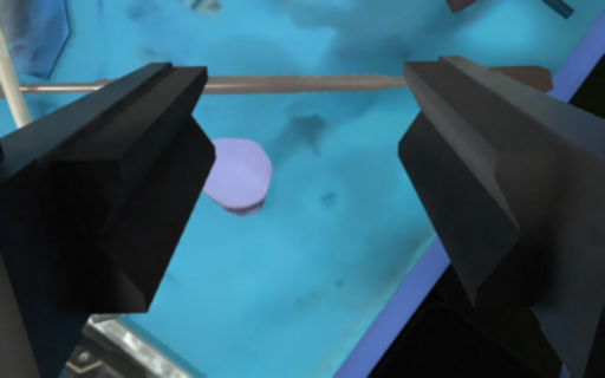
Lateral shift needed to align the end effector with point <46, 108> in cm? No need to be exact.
7 cm to the left
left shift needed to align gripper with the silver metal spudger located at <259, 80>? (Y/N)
Y
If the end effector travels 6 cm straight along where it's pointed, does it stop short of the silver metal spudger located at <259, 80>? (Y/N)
N
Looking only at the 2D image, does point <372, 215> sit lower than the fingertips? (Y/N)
Y
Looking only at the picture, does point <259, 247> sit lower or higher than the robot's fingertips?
lower
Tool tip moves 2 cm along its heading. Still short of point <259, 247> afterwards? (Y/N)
N
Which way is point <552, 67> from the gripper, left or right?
right
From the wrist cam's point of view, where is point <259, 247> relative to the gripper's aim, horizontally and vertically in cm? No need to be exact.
1 cm to the left and 4 cm down
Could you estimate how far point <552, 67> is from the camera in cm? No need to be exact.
14 cm
